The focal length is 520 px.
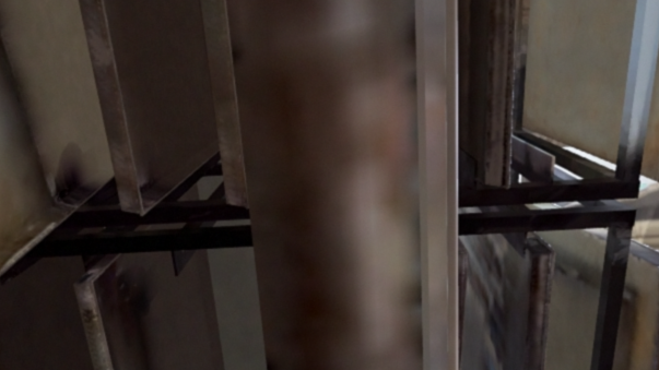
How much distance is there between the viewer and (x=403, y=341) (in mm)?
60

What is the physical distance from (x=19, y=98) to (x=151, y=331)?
384mm

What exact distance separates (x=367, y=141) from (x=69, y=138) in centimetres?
65.2

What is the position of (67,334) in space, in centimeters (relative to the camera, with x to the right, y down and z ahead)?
(-46.8, 26.8, 91.0)

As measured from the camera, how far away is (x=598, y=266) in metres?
0.661

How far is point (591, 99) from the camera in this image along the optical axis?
0.679m

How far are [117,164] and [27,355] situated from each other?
479 mm

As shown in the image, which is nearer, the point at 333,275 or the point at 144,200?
the point at 333,275

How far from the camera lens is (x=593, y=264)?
0.671 meters

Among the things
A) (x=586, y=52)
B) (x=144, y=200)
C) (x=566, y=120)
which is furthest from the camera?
(x=566, y=120)

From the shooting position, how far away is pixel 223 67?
0.497m

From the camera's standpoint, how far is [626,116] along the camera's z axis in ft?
1.836

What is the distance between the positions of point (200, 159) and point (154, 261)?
17.9 centimetres

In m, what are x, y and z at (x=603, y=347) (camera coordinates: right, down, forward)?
(0.337, 0.200, 0.618)

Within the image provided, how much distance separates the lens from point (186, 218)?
1.918ft

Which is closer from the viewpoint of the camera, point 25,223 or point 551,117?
point 25,223

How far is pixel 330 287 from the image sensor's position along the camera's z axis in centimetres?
6.0
